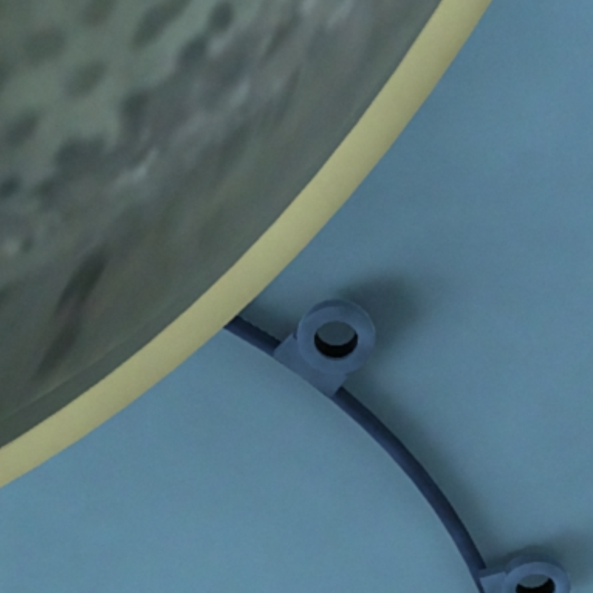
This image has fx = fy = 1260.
Range to the surface at x=37, y=281?
I'd estimate 21 centimetres.
Compute the depth of the surface at x=126, y=95 in camera coordinates.
It's 22 centimetres away.
Less than 40 centimetres from the camera: is that where the surface at x=68, y=78 is? Answer yes or no.
Yes.
Depth comparison between the surface at x=296, y=107 and the surface at x=0, y=144: which is farther?
It would be the surface at x=0, y=144.
how far apart the surface at x=37, y=281 and the surface at x=143, y=84
~4 centimetres
Distance from camera to the surface at x=51, y=143: does it exceed 10 centimetres? Answer yes or no.
Yes.
For this image, determine the depth of the surface at x=143, y=84.
Close to 22 centimetres.
